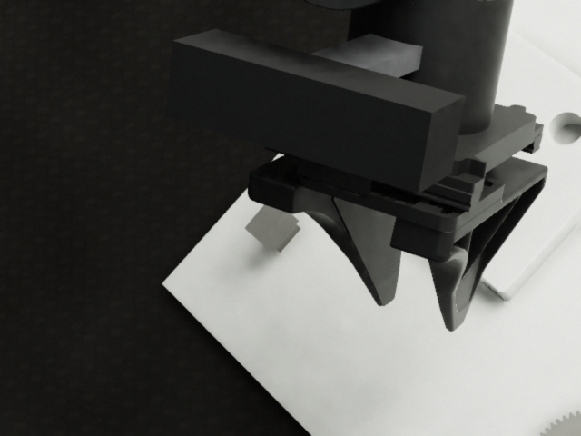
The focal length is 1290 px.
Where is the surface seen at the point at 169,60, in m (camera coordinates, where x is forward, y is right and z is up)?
(0.752, -0.070, 0.092)

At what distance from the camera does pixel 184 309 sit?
691 mm

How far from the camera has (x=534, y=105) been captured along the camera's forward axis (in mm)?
633

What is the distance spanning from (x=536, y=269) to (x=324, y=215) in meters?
0.167

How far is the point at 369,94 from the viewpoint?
37.9 cm

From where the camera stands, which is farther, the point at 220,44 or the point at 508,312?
the point at 508,312

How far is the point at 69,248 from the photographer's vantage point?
0.734 metres

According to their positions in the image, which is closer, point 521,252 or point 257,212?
point 521,252

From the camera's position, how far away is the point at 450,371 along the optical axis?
61.7cm

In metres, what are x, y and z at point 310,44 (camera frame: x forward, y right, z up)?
(0.719, 0.011, 0.096)

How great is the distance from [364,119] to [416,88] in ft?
0.071

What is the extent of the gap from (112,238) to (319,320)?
14.1 cm

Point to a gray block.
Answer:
[278,229]

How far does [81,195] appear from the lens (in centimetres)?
74.3

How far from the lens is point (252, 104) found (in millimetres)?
399

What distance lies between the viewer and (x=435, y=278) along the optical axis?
501 mm

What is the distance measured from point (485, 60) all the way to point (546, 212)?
17.7 centimetres

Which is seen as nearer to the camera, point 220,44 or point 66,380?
point 220,44
